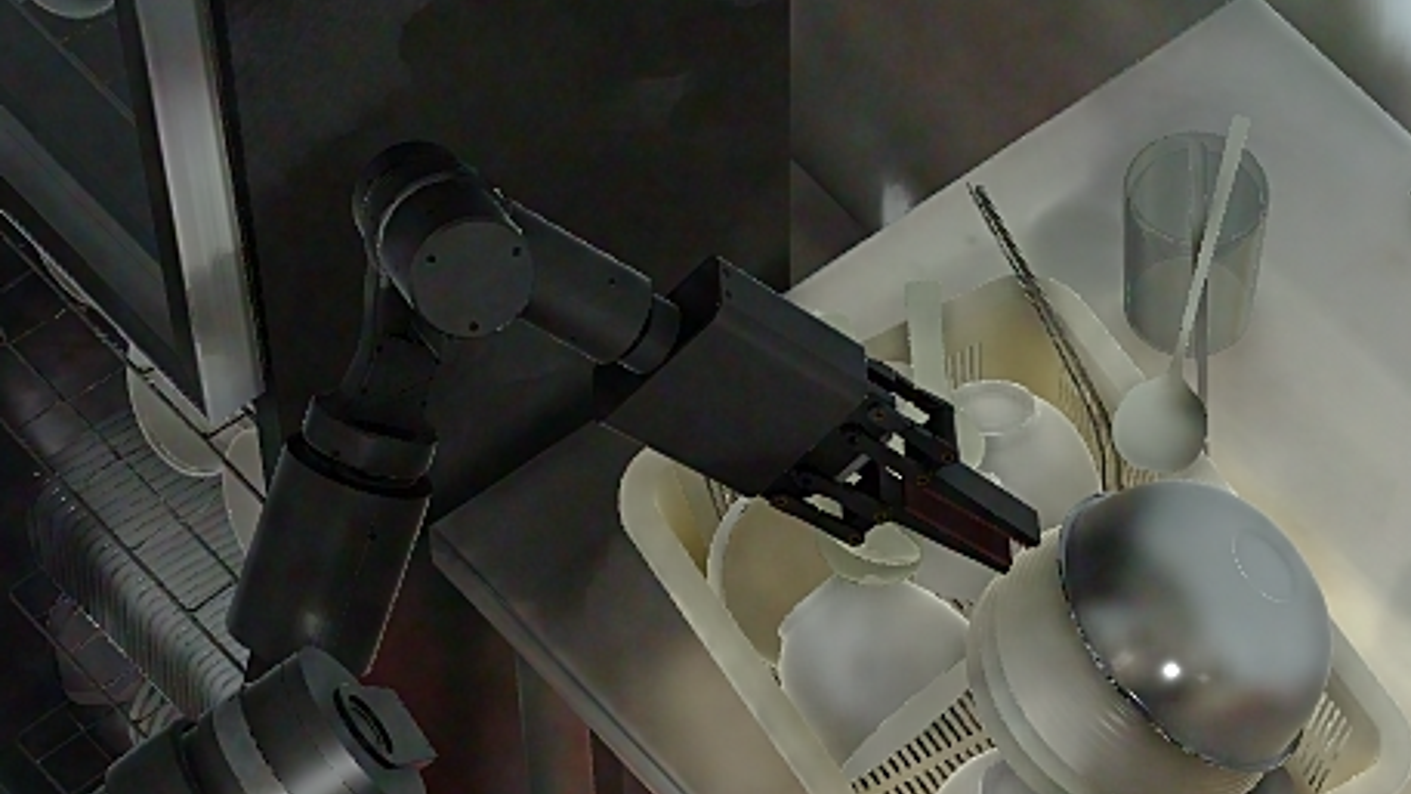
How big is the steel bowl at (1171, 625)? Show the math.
Actual span ≈ 16.3 cm
Edge pixels: (1085, 497), (1307, 719)
Apparent span = √((1307 − 1085)² + (719 − 497)²) = 314 px
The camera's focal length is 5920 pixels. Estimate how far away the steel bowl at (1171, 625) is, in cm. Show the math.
Distance from the camera = focal length × actual span / apparent span = 5920 × 16.3 / 314 = 307.3 cm
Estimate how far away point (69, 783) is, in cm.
392.8
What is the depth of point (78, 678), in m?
3.890
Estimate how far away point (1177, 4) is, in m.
3.499
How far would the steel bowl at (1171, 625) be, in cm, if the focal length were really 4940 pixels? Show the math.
Distance from the camera = focal length × actual span / apparent span = 4940 × 16.3 / 314 = 256.4 cm
